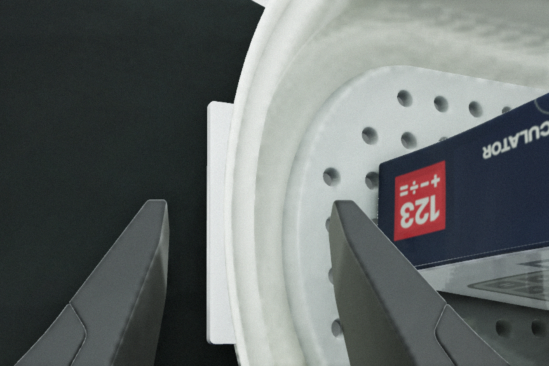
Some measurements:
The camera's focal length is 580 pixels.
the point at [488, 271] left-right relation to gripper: Right.
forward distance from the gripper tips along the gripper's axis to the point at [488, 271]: 0.010 m.
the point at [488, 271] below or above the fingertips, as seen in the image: Below.
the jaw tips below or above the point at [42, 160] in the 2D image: Below.
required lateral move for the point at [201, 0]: Left.
